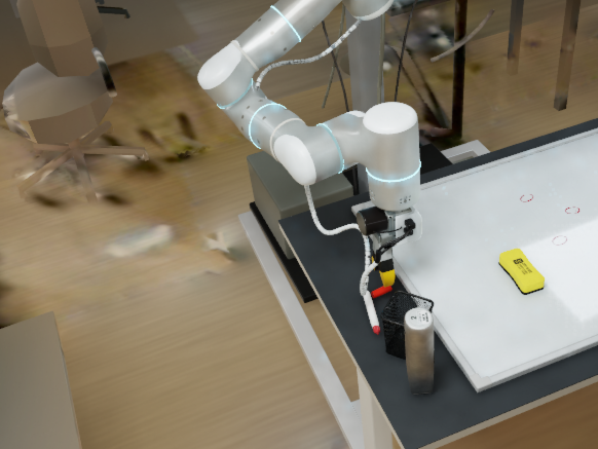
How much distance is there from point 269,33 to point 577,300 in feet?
2.88

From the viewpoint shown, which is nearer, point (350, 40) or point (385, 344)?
point (385, 344)

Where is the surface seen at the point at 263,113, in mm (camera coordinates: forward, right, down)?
(1524, -73, -229)

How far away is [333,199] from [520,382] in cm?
132.5

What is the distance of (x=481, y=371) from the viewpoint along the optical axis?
1.39m

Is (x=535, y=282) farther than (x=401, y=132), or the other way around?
(x=535, y=282)

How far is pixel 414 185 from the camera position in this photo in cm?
136.9

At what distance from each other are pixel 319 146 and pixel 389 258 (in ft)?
0.94

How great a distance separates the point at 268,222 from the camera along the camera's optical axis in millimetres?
2822

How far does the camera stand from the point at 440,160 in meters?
3.06

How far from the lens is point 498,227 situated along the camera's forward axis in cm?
169.2

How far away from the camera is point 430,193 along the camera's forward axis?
1814 mm

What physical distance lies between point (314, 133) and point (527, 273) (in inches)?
21.48

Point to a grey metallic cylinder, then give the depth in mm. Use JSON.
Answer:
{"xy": [418, 330], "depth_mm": 1237}

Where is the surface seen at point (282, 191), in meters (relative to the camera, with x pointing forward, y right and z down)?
(2.628, -0.060, -0.117)

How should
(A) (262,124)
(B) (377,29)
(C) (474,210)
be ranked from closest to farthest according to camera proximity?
(A) (262,124) < (C) (474,210) < (B) (377,29)

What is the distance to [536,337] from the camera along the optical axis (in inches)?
56.67

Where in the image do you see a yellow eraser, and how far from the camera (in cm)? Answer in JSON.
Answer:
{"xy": [509, 261], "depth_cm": 156.8}

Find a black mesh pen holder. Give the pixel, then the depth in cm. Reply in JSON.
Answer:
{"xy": [394, 348], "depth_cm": 144.2}

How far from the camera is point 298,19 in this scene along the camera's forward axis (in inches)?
65.18
